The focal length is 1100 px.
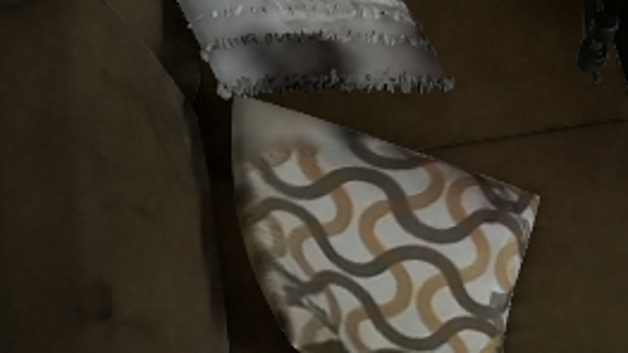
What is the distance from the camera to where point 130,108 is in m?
1.529

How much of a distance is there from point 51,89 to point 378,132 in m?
0.620

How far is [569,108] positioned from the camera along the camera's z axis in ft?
6.253

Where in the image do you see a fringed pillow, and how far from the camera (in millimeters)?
(299, 25), 1723 millimeters

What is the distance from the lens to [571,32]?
196.6cm

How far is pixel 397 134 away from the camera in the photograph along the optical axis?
1.901 meters

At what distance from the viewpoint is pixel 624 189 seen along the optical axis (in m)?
1.825

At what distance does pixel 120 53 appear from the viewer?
1.553 meters

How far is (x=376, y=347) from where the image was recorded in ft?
5.095

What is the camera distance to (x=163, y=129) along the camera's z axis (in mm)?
1609

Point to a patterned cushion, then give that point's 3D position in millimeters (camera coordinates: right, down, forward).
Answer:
[347,223], at (49, 68, 1624)

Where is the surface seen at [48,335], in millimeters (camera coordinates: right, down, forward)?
(-325, 195, 1347)

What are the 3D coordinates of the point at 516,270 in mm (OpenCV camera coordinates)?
(314, 146, 1718)
